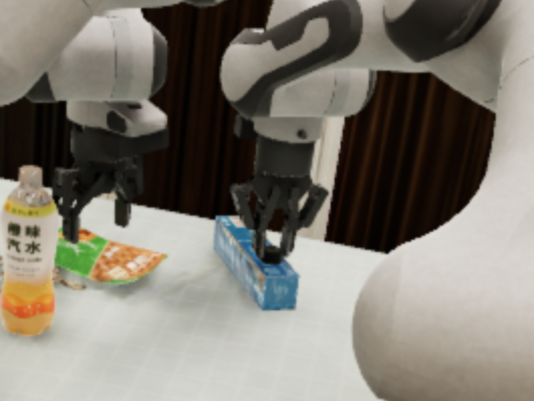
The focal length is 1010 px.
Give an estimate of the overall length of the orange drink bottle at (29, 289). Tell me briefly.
My estimate is 0.21 m.
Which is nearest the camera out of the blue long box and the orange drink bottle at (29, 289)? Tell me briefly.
The orange drink bottle sits closer.
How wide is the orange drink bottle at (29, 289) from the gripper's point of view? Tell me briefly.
About 0.06 m, judging by the image.
